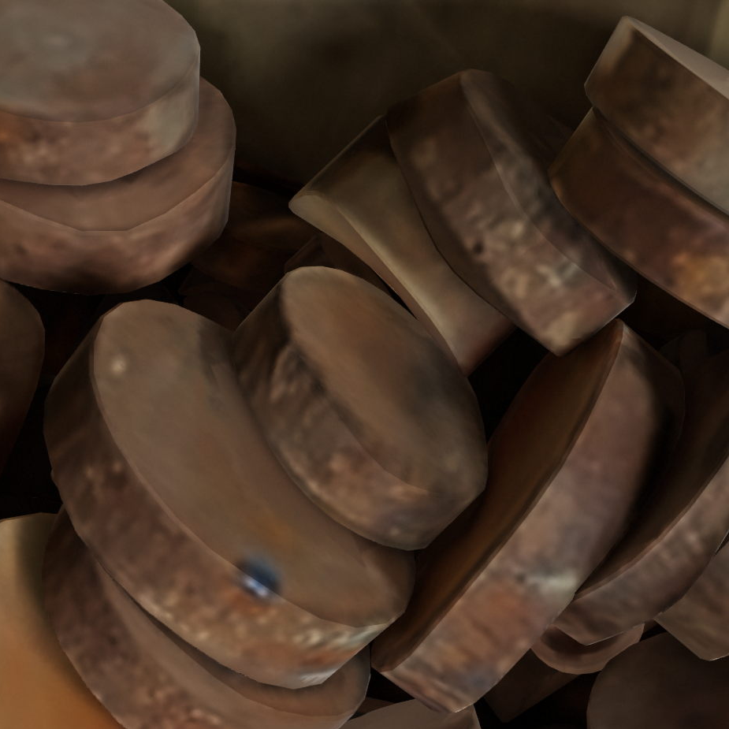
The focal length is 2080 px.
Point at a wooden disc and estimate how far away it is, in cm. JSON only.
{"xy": [356, 408], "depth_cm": 42.5}
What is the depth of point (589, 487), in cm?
39.6
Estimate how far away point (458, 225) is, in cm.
40.6
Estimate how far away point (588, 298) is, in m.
0.41
